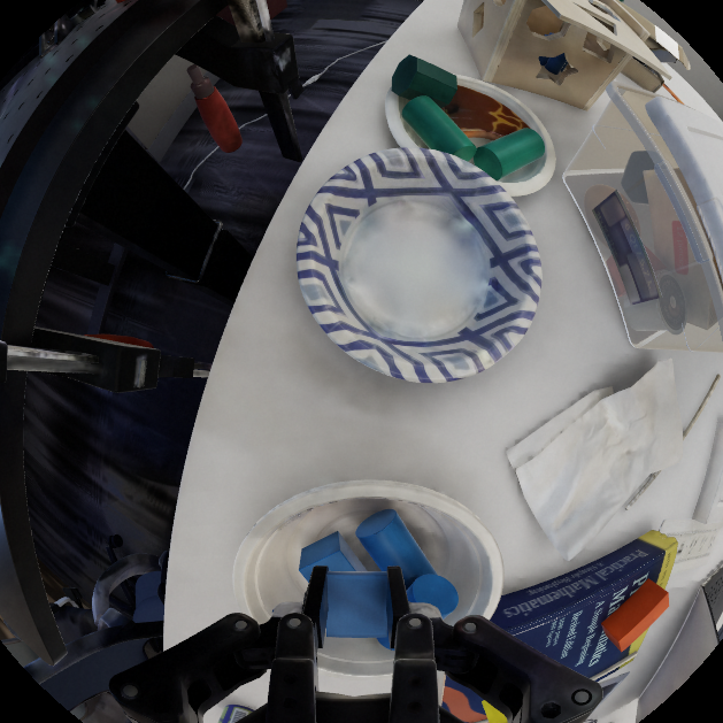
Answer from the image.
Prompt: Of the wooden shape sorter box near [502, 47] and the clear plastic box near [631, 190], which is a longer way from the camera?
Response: the wooden shape sorter box

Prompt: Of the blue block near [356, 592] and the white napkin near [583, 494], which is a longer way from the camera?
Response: the white napkin

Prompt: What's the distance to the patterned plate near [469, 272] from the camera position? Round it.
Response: 20 centimeters

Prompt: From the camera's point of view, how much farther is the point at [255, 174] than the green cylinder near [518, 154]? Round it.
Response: 81 centimeters

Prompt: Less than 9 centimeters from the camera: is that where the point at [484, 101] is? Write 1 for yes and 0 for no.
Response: 0

